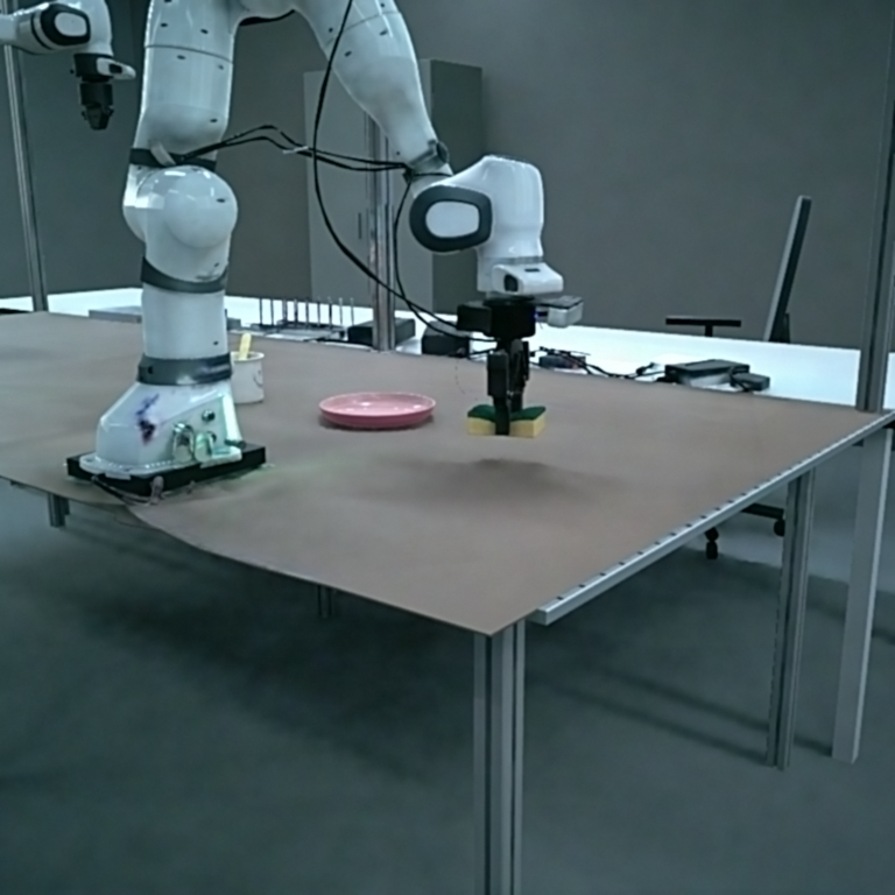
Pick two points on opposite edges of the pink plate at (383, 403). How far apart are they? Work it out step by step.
Actual span ≈ 18.6 cm
Edges: (321, 410), (432, 410)
Span in pixels = 432 - 321 = 111 px
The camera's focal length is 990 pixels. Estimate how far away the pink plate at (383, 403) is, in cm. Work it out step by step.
Depth = focal length * actual span / span in pixels = 990 * 18.6 / 111 = 165.9 cm
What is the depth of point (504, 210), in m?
1.29
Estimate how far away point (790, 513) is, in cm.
186.0
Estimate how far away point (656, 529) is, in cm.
113.0
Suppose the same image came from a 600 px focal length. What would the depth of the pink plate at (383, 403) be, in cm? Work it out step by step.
Depth = focal length * actual span / span in pixels = 600 * 18.6 / 111 = 100.5 cm
